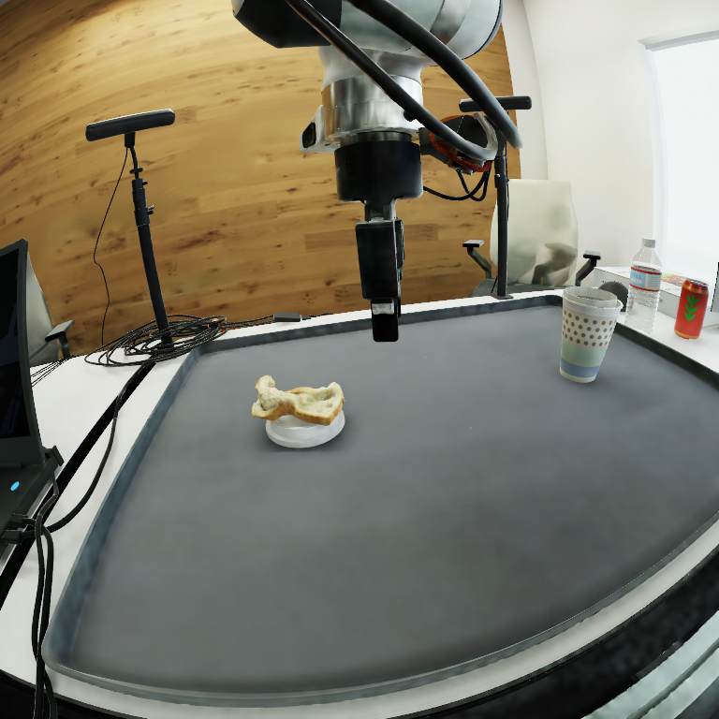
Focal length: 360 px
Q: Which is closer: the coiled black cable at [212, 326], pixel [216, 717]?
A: Pixel [216, 717] is closer.
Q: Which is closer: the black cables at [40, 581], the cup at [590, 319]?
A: The black cables is closer.
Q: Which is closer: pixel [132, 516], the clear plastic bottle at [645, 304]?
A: Pixel [132, 516] is closer.
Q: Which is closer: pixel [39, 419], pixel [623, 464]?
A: Pixel [623, 464] is closer.
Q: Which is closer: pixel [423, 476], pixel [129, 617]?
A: Pixel [129, 617] is closer.
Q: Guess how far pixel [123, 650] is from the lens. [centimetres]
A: Roughly 14.8 cm from the viewpoint.
